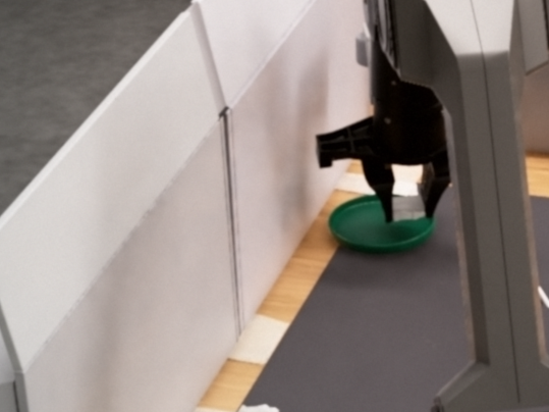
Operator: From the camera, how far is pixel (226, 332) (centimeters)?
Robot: 161
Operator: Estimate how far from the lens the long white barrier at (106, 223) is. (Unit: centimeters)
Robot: 138
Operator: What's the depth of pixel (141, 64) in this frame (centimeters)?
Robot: 144
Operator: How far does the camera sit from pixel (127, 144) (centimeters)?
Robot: 141
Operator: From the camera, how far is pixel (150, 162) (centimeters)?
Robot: 144
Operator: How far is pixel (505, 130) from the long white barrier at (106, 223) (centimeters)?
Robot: 28
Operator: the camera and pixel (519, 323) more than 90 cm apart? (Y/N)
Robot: Y
